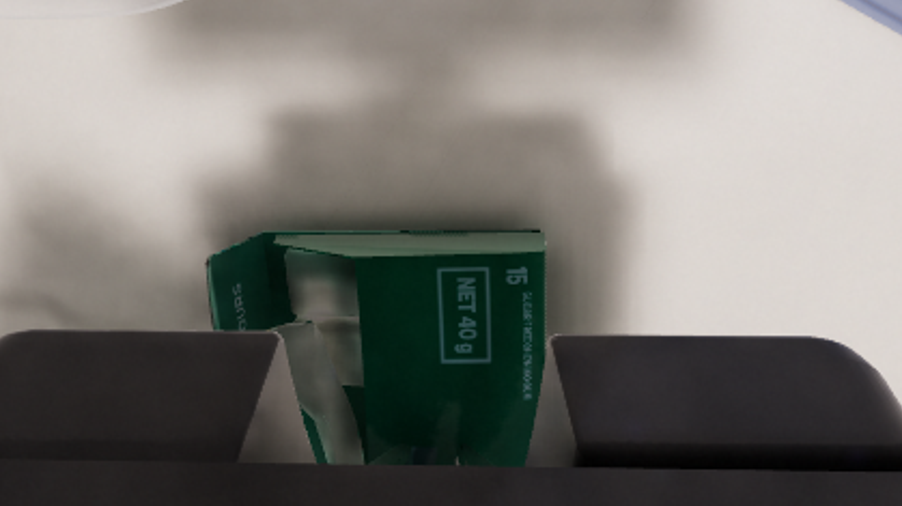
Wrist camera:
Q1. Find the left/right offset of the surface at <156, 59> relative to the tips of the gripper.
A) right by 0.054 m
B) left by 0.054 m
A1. B

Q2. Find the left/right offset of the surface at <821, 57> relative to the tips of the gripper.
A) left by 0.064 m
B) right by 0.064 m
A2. B

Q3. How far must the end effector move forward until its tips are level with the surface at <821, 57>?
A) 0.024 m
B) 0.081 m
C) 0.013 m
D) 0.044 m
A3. A

